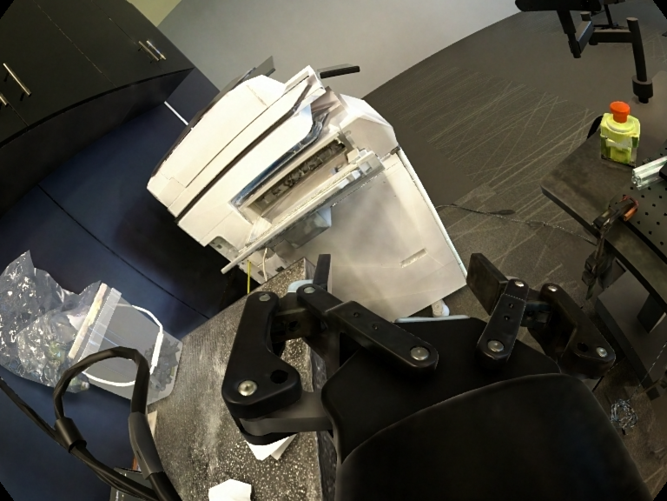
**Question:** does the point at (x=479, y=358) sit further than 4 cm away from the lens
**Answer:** Yes

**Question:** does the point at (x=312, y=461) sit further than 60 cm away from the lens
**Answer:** No

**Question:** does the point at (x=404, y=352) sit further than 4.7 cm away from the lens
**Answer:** Yes

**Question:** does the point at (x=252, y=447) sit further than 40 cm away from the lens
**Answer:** No

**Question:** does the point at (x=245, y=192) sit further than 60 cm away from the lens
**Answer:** Yes

